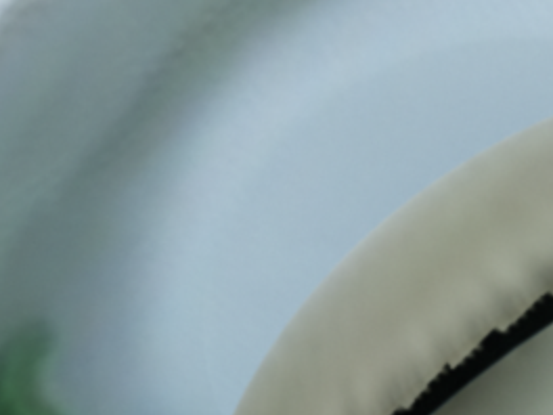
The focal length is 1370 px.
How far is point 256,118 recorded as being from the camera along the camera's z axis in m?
0.17

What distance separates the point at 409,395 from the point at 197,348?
0.344ft

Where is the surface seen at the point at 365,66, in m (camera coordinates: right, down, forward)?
(0.011, -0.017, 0.170)

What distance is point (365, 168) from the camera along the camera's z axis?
0.18 meters

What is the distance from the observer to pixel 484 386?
0.13m

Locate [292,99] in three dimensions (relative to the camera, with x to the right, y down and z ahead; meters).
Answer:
(0.002, -0.013, 0.169)

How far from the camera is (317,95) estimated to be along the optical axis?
0.558 feet

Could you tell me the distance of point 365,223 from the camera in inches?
7.08

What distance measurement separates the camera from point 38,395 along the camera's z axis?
0.17 meters

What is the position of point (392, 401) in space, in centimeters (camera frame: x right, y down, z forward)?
(0.7, 1.1, 7.9)

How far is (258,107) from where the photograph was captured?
6.60 inches

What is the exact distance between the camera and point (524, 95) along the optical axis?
0.18 meters

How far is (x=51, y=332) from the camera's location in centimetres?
16.7
